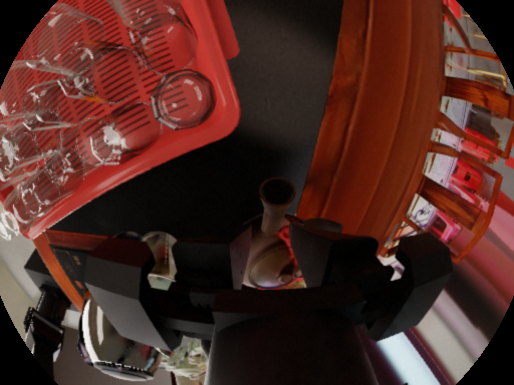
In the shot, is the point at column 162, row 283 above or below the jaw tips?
The point at column 162, row 283 appears below the jaw tips in the shot.
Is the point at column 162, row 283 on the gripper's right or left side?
My answer: left.
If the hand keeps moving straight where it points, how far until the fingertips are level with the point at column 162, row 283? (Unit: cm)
Around 2.0 cm forward.
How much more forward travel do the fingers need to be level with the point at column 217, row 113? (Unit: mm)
7 mm or so.
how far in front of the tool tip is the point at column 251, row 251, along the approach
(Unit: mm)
33 mm or so.
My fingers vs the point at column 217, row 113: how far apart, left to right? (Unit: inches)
I'd say 1.6 in left.
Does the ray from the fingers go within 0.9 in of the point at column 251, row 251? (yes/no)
No
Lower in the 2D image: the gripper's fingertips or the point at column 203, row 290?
In the 2D image, the point at column 203, row 290 appears lower than the gripper's fingertips.
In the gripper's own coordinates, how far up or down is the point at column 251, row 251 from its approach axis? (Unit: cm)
Move the gripper 4.7 cm down.
